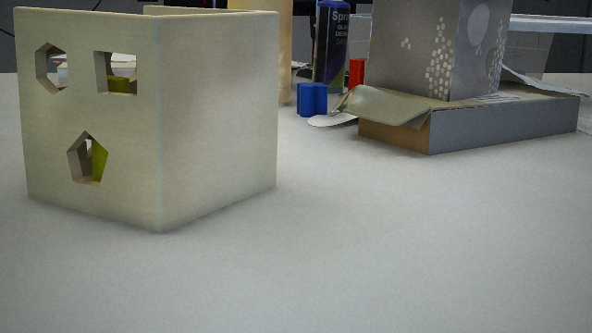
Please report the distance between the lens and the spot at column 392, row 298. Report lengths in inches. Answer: 14.3 in.
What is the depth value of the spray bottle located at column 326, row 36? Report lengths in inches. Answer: 40.4 in.
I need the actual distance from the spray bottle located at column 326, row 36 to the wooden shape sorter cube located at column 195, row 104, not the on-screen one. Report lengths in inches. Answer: 23.6 in.
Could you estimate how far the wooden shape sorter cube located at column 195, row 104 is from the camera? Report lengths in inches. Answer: 18.0 in.
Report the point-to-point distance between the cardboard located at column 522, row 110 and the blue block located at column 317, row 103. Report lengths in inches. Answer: 9.9 in.
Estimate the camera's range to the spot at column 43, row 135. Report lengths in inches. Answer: 19.4 in.
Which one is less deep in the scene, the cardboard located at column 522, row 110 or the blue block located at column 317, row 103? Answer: The cardboard.
